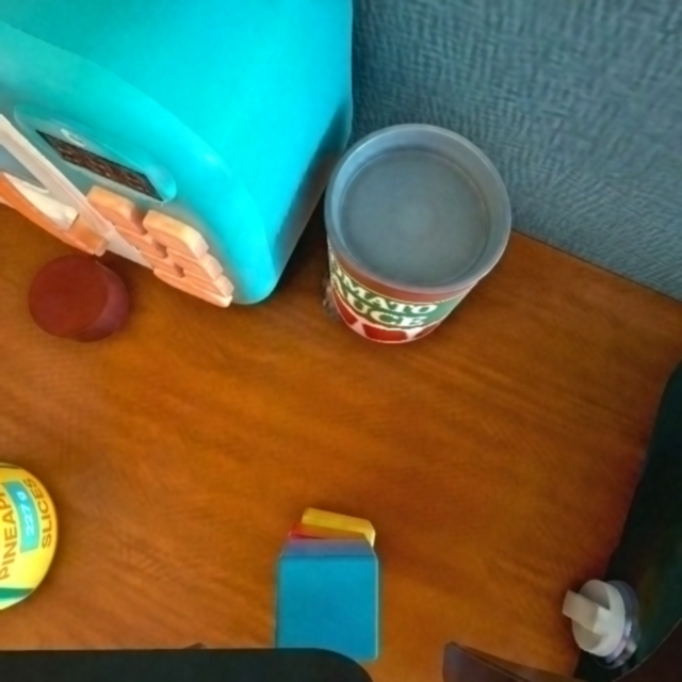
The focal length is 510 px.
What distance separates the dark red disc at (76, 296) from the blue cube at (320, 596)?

about 17.7 cm

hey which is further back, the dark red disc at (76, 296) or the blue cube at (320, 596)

the dark red disc

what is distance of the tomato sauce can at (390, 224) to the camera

about 19.5 cm

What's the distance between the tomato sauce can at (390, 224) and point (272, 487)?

about 13.4 cm

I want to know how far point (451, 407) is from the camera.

about 25.2 cm

